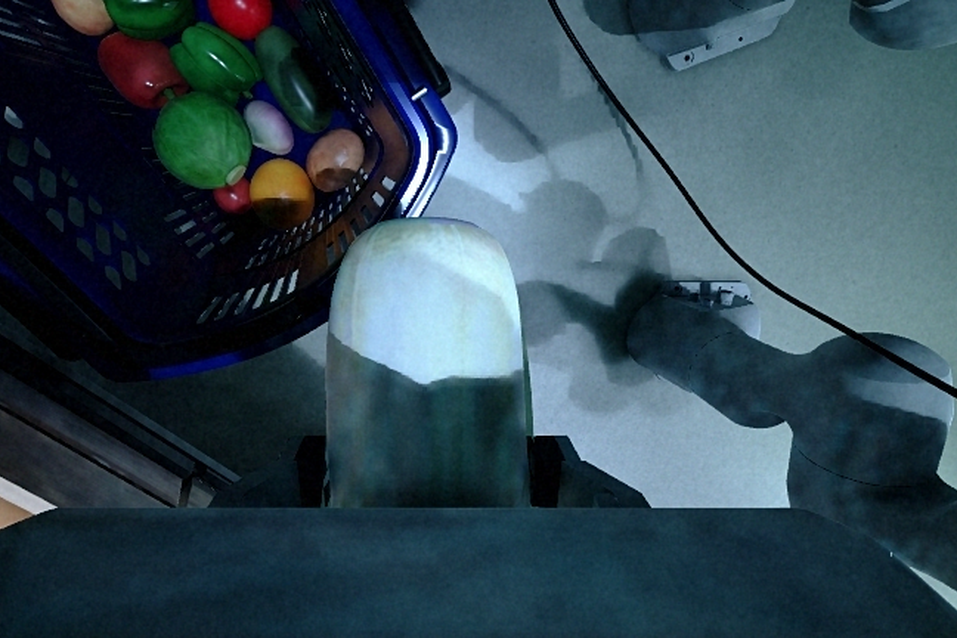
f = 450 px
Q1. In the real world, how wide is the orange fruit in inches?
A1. 3.1

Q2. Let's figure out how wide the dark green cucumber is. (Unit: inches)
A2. 2.3

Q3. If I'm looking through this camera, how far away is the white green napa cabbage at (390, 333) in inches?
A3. 4.7

